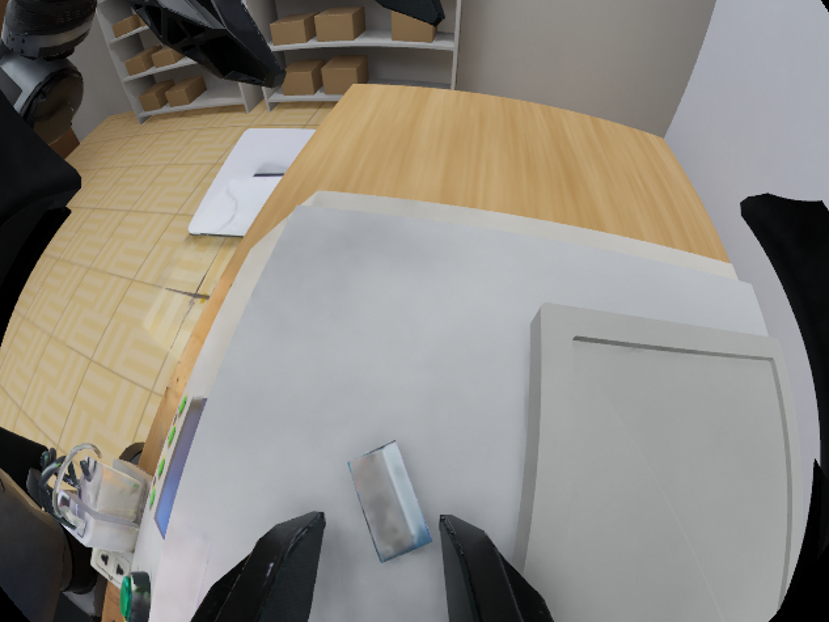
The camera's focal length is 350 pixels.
In the left-right direction, the silver metal blade is displaced from the claw by 0.3 cm to the right.
The arm brings its fingertips to the plugged charger by translating the gripper 17.3 cm to the left, 8.6 cm down and 3.6 cm forward.
In this image, the surface at (723, 297) sits on the gripper's right.
Counting only the direction the gripper points, the silver metal blade is ahead of the jaw tips by 1.5 cm.
The sideways and vertical offset from the gripper's axis to the surface at (360, 322) is 1.1 cm to the left and 5.2 cm up.
